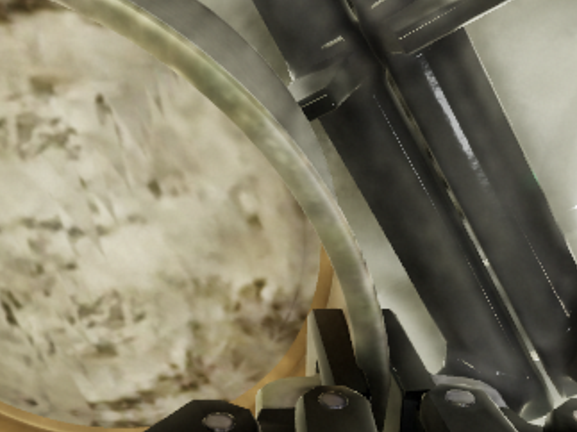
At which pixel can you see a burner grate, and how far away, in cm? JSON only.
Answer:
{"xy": [302, 31], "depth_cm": 20.9}

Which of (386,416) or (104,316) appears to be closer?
(386,416)

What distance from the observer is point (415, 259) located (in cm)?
23.7

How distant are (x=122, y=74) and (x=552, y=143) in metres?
0.142

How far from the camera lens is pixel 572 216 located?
0.863 ft

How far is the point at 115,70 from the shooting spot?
177 mm

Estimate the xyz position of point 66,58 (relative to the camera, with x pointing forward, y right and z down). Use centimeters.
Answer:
(17.7, -5.0, -3.6)

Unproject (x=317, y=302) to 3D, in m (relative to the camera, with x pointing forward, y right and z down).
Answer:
(0.200, 0.007, 0.022)

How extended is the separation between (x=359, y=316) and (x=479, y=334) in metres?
0.119

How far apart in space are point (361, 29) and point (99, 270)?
0.093 metres

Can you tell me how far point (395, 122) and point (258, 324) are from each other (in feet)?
0.217

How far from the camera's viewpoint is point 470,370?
250 mm

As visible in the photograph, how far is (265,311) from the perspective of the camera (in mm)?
203

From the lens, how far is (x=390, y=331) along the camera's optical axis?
0.512ft

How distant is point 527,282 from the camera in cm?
23.5

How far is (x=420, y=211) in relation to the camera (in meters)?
0.227

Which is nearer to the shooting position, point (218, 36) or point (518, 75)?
point (218, 36)

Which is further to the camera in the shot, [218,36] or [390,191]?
[390,191]
